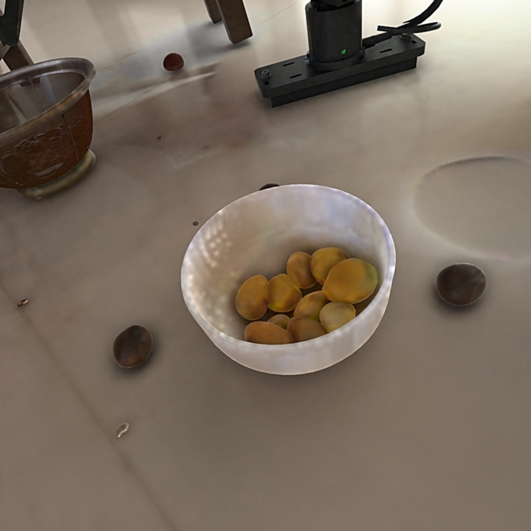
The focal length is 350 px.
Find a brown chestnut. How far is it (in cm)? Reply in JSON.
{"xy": [134, 339], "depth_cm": 22.9}
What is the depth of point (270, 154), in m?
0.37
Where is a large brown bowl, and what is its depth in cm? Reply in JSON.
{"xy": [45, 147], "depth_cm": 34.2}
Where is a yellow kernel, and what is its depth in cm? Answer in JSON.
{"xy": [344, 276], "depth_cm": 19.8}
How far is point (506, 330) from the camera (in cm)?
20.4
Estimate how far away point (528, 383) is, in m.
0.18
